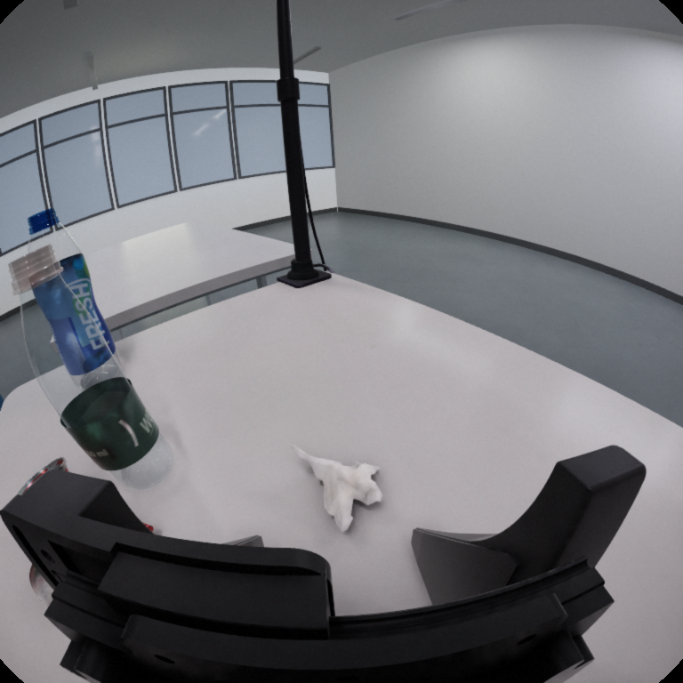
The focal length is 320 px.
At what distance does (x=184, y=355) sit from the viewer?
35.7 centimetres

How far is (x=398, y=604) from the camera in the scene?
12.9 cm

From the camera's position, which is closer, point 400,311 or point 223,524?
point 223,524

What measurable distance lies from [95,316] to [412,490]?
35.7 centimetres

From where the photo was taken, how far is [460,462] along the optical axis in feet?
0.685

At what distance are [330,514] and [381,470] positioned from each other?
0.170ft

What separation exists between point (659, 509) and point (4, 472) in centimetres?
58.8

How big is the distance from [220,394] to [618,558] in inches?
13.86

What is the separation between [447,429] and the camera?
0.780ft

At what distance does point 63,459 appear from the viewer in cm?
15.5

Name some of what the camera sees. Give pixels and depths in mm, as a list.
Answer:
- clear plastic bottle [86,402]: 138 mm
- white table [118,274]: 751 mm
- crumpled white paper [332,473]: 182 mm

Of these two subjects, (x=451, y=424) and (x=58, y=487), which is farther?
(x=451, y=424)

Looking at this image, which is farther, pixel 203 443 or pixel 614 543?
pixel 203 443

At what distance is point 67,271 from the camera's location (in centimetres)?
23.7

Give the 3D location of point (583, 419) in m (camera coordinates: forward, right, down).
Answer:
(0.224, 0.216, 0.069)

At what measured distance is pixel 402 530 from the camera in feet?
0.556

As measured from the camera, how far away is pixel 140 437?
0.569ft

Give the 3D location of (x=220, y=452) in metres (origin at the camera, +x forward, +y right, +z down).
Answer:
(0.230, -0.095, 0.087)
